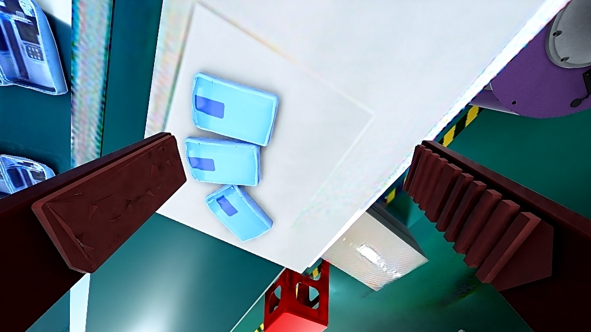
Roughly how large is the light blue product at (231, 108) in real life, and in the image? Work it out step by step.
True size ≈ 9.6 cm
Opposite edges: (192, 98), (274, 120)
Size in the image = √((274 - 192)² + (120 - 98)²) = 85 px
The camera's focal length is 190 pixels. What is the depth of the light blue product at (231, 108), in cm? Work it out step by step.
Distance = focal length · true size / size in the image = 190 · 9.6 / 85 = 21.5 cm
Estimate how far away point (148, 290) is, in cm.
45.2
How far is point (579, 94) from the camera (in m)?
0.618
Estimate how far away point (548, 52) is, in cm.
56.7
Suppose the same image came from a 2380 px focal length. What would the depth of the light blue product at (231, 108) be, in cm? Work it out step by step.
Distance = focal length · true size / size in the image = 2380 · 9.6 / 85 = 268.8 cm
